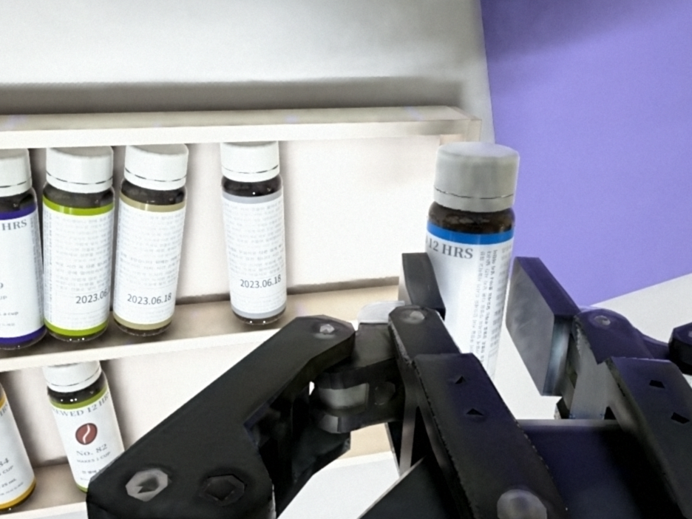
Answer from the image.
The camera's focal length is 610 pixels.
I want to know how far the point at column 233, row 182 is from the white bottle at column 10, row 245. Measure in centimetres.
~8.1 cm
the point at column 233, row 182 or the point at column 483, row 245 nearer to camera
the point at column 483, row 245
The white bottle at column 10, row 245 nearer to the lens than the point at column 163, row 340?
yep
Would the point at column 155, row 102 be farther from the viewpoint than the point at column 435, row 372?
yep
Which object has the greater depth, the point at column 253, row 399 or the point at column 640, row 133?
the point at column 640, row 133
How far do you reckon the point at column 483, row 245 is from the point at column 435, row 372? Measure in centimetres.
~6.5 cm
